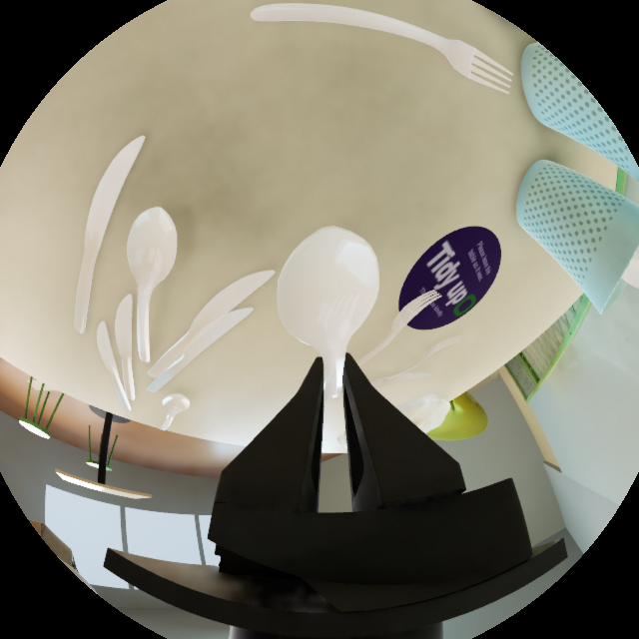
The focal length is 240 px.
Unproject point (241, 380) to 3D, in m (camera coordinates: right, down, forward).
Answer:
(-0.079, 0.062, 0.231)

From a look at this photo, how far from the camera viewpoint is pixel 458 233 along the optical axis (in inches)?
6.21

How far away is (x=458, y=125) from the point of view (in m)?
0.10

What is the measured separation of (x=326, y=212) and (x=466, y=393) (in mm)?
1980

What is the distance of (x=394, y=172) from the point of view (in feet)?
0.39

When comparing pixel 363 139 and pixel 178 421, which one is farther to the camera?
pixel 178 421

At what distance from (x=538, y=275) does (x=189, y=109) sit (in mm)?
383

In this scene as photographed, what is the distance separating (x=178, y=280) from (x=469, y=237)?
0.709 ft

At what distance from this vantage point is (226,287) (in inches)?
5.91

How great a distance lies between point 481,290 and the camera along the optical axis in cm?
21.5

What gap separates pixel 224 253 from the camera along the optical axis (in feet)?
0.44

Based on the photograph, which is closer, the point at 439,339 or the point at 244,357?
the point at 244,357

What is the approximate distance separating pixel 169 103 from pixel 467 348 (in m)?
0.40

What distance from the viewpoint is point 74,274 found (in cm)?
10.4

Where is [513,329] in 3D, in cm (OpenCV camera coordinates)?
(32.4, 1.7, 31.6)

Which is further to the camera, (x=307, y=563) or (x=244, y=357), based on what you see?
(x=244, y=357)

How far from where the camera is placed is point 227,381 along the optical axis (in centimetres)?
22.7
